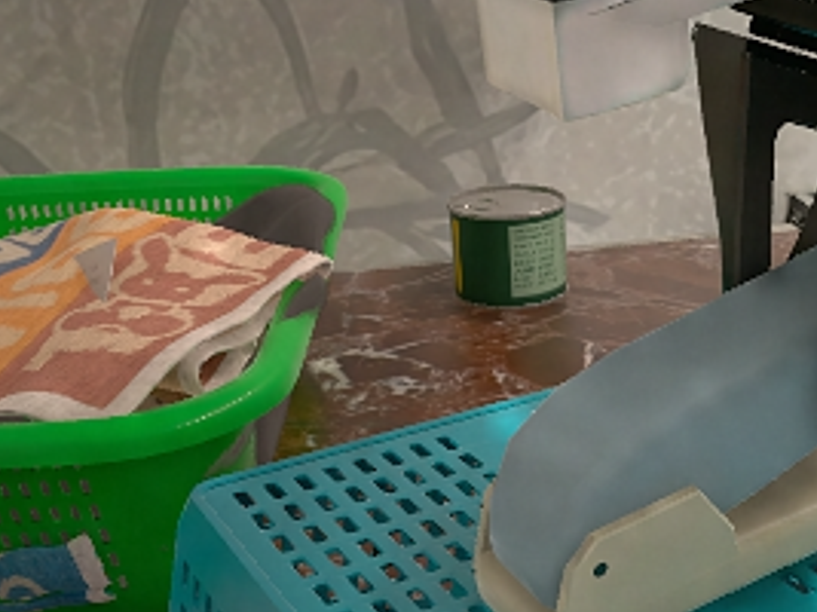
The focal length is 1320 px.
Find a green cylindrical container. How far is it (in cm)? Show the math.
Position in the image: (530, 227)
Edge pixels: (453, 248), (565, 244)
Apparent size = √((565 - 453)² + (248 - 244)²) = 112 px
Actual size ≈ 7.0 cm
Distance = focal length · actual size / apparent size = 1320 · 7.0 / 112 = 82.5 cm
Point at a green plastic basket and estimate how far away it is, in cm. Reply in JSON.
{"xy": [133, 475], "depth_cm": 46.5}
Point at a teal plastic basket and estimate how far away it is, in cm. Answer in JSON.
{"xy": [231, 570], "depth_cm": 34.4}
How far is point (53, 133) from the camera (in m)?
0.905
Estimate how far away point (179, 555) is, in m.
0.377
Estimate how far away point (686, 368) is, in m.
0.285
